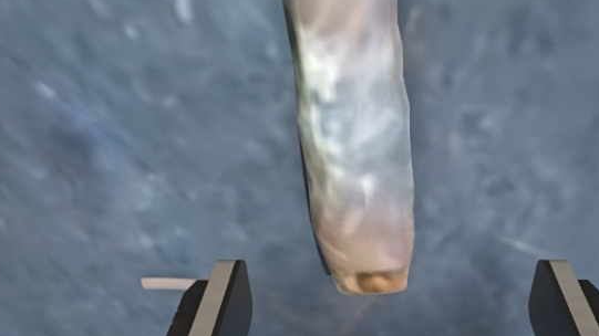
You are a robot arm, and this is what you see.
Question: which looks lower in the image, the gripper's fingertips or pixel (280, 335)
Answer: pixel (280, 335)

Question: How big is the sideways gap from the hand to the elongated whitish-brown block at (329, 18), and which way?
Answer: left: 2.0 cm

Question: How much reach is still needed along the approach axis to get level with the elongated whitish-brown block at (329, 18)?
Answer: 8.0 cm

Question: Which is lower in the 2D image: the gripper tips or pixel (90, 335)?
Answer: pixel (90, 335)

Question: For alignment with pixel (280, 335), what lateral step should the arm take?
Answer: left: 5.7 cm

